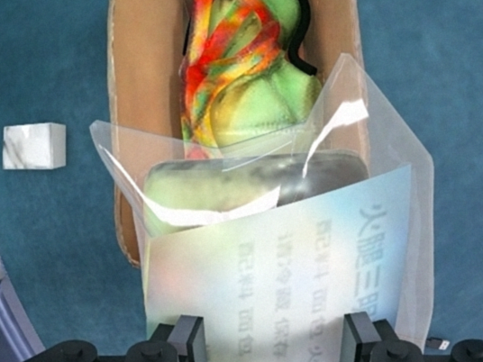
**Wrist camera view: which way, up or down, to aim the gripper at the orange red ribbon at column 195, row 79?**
Up

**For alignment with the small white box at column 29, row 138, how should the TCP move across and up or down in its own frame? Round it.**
Left by 27 cm; up by 6 cm

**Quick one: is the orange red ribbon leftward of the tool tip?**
Yes

